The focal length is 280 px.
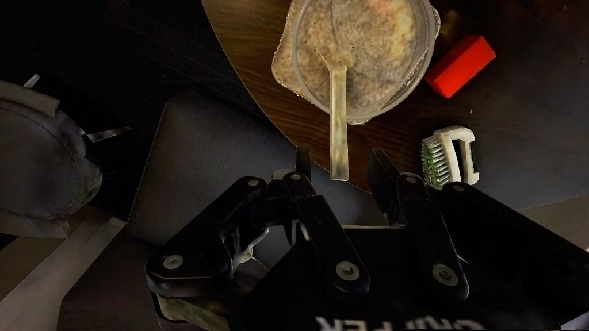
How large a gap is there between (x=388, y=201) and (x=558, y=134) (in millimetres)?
380

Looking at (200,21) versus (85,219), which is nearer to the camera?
(200,21)

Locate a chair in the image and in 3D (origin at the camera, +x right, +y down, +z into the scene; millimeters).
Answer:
[58,151], at (-845, -48, 993)

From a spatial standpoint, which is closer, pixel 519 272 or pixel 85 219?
pixel 519 272

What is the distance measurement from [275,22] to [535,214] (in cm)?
100.4

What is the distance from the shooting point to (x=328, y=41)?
0.193 m

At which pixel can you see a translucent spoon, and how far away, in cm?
[336,127], 17.8 cm

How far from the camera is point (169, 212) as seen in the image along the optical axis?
4.164ft

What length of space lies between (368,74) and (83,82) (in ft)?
5.322

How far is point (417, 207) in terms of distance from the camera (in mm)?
97

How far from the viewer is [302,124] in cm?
34.6

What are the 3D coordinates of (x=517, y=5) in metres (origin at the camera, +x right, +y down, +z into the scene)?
(0.236, -0.169, 0.292)

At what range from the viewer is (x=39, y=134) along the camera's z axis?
96.3 centimetres

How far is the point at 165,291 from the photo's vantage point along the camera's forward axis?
75 millimetres

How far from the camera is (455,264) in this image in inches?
2.92

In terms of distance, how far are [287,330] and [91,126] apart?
1775 mm

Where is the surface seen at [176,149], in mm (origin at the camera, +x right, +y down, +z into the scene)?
(-482, -64, 1129)

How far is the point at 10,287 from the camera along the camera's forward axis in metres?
1.175

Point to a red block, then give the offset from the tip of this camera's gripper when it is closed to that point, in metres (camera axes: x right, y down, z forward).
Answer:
(457, 59), offset (0.143, -0.107, 0.118)

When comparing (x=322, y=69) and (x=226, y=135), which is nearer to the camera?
(x=322, y=69)
